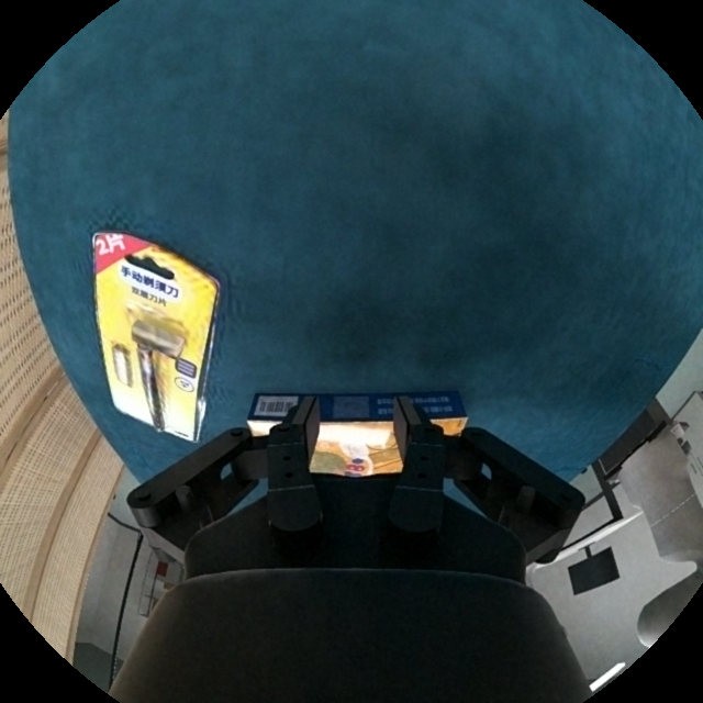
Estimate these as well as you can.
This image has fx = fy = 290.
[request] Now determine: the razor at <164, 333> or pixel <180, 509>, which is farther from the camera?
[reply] razor at <164, 333>
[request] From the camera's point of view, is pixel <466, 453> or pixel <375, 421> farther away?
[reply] pixel <375, 421>
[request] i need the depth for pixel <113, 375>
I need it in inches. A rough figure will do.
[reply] 8
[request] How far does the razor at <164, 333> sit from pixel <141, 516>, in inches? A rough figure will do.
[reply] 5
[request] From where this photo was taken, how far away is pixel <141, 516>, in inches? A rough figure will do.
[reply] 2
